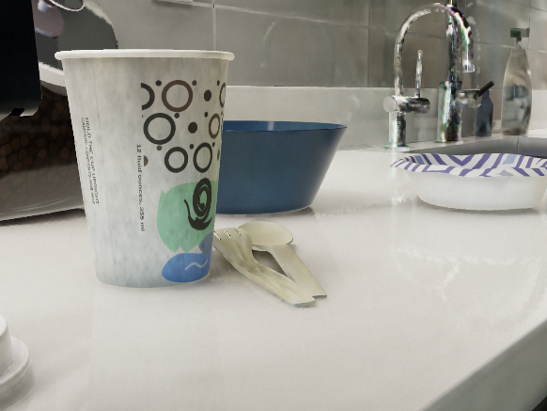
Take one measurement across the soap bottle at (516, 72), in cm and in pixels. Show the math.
Actual size ~ 23.3 cm
Edges: (516, 28), (516, 135)
Apparent size = 135 - 28 = 107 px
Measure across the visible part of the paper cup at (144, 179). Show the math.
Actual size ~ 11.4 cm
Edges: (144, 49), (144, 287)
Apparent size = 287 - 49 = 238 px
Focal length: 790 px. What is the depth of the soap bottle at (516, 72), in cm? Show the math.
Distance from the camera = focal length * actual size / apparent size = 790 * 23.3 / 107 = 172.0 cm
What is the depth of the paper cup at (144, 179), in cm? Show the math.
Distance from the camera = focal length * actual size / apparent size = 790 * 11.4 / 238 = 37.8 cm
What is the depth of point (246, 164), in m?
0.590
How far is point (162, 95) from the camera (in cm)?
36.7
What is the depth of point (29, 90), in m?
0.195
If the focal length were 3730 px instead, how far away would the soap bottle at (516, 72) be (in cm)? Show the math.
Distance from the camera = focal length * actual size / apparent size = 3730 * 23.3 / 107 = 812.2 cm
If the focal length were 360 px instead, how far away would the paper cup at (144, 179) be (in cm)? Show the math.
Distance from the camera = focal length * actual size / apparent size = 360 * 11.4 / 238 = 17.2 cm
